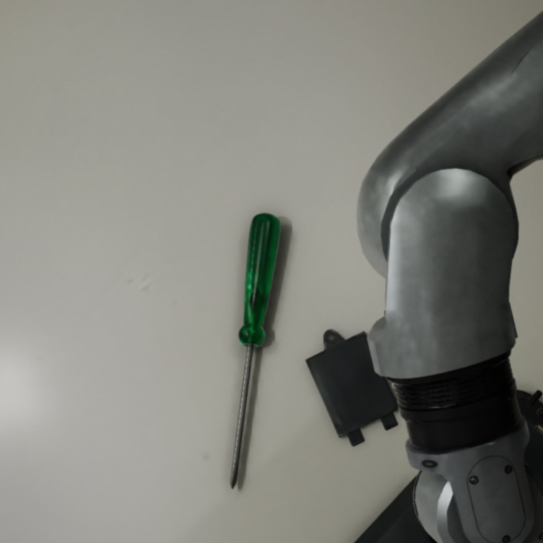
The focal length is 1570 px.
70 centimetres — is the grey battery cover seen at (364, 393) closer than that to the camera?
No.
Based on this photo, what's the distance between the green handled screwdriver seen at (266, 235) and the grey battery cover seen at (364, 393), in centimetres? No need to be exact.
13 centimetres.
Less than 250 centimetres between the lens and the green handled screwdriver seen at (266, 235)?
Yes.
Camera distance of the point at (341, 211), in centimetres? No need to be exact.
110 centimetres.
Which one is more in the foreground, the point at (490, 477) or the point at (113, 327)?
The point at (490, 477).
